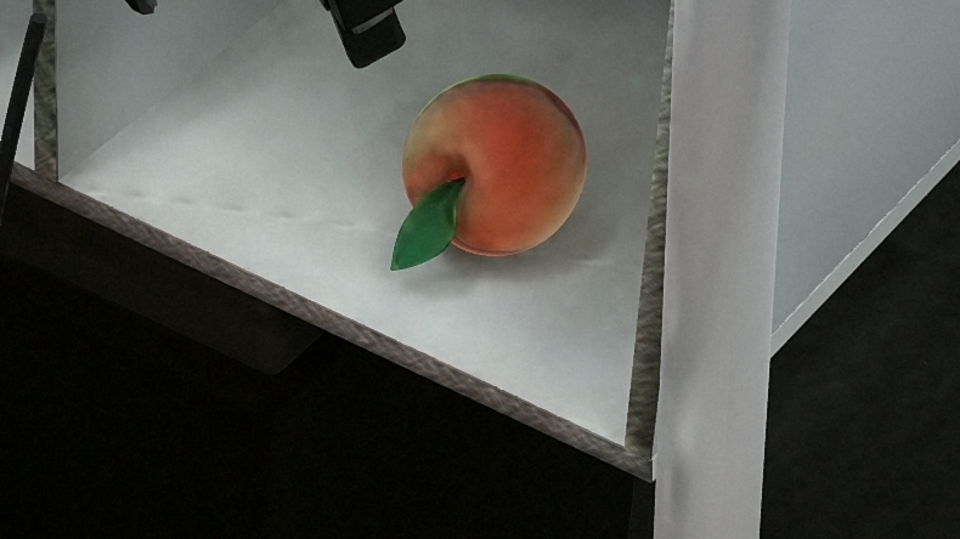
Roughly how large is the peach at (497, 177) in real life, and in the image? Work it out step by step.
Physical size ≈ 7.6 cm
Edge pixels: (402, 167), (583, 186)
Size in the image = √((583 - 402)² + (186 - 167)²) = 182 px
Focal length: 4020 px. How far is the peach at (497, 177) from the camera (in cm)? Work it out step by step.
Distance = focal length · physical size / size in the image = 4020 · 7.6 / 182 = 167.9 cm
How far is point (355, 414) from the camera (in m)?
1.783
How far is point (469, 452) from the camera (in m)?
1.912
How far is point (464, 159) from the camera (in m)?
1.670
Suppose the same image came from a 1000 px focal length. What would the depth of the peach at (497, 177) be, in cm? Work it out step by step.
Distance = focal length · physical size / size in the image = 1000 · 7.6 / 182 = 41.8 cm
